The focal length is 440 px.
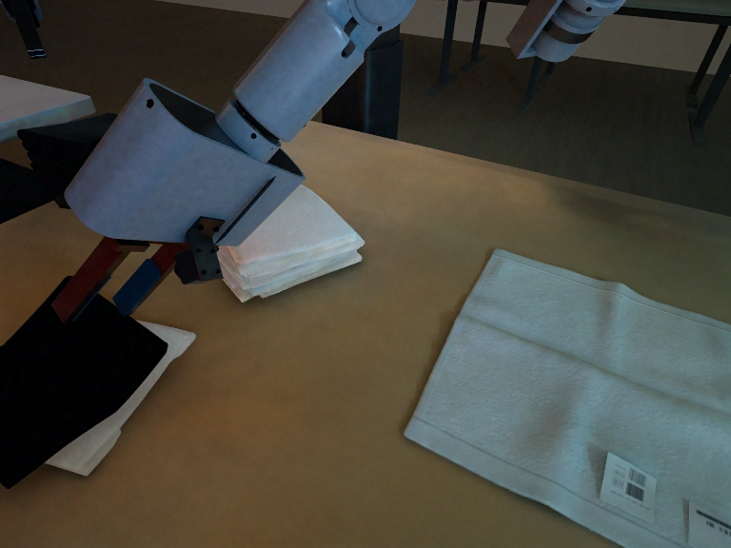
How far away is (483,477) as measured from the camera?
0.34 m

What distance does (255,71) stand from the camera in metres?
0.28

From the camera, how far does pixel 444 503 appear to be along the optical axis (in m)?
0.33

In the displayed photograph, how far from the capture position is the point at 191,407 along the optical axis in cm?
38.3

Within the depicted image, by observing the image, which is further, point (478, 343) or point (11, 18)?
point (11, 18)

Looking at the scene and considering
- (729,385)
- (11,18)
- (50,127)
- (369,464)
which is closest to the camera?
(369,464)

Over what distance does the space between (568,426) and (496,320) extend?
5.23 inches

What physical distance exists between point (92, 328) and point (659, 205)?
2.540 feet

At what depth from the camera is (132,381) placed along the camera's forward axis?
1.213ft

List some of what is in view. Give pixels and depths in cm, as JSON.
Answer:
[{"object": "folded white towel", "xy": [265, 290], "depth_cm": 47.8}, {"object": "folded black towel", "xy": [70, 167], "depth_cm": 61.2}]

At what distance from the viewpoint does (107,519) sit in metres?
0.31

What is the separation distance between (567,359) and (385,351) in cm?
17.5

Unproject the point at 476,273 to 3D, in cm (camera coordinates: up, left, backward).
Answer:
(0.1, -13.6, -54.1)

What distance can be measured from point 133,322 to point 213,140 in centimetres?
21.9

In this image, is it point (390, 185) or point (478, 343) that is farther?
point (390, 185)

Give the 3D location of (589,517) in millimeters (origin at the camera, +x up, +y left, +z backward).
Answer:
(-176, -163, -319)

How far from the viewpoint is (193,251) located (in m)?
0.32

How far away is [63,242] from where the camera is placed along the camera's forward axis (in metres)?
0.57
